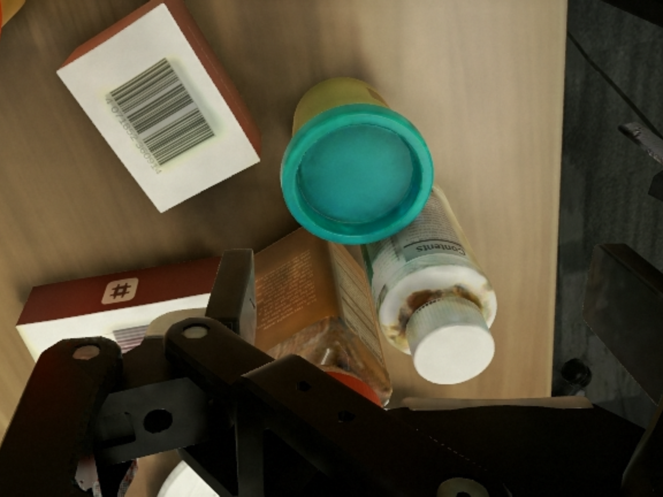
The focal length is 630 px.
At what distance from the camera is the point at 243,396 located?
9.3 cm

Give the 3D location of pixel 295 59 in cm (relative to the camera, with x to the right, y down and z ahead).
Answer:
(-1.4, -7.4, 24.4)

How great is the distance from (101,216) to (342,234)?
117 millimetres

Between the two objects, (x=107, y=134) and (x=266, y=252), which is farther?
(x=266, y=252)

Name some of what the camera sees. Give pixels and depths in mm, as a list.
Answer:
- small white red box (164, 128): 224 mm

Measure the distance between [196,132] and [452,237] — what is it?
101 mm

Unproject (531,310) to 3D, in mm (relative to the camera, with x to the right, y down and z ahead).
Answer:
(100, 31, 323)

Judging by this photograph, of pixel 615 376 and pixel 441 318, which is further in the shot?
pixel 615 376

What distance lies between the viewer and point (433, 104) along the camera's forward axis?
259 millimetres

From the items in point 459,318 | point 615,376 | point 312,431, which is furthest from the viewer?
point 615,376

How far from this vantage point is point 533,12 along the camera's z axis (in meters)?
0.243

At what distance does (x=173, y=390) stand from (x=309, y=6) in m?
0.171

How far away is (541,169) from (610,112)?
128.3 cm

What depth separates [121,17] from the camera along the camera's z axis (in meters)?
0.230

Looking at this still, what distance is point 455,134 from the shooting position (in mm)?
267

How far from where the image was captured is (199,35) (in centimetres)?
22.8

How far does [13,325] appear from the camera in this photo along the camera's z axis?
0.302 m

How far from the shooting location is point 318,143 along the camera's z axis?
210 mm
